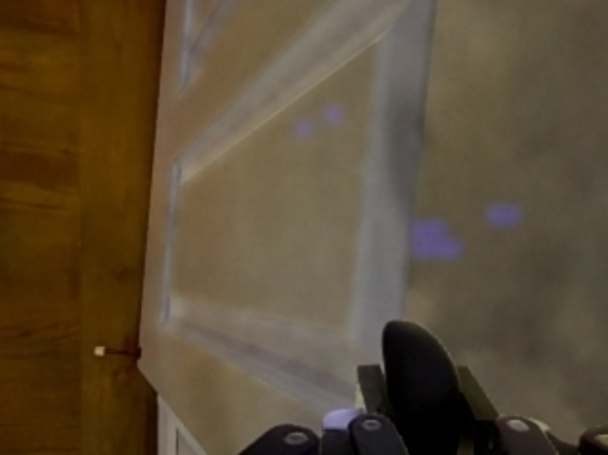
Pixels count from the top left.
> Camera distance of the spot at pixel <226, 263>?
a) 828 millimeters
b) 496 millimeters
b
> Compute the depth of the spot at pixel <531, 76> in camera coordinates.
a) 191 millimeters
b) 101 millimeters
a
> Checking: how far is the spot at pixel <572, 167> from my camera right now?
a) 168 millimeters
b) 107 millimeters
a
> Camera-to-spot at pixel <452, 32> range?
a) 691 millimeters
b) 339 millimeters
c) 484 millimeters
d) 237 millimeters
d
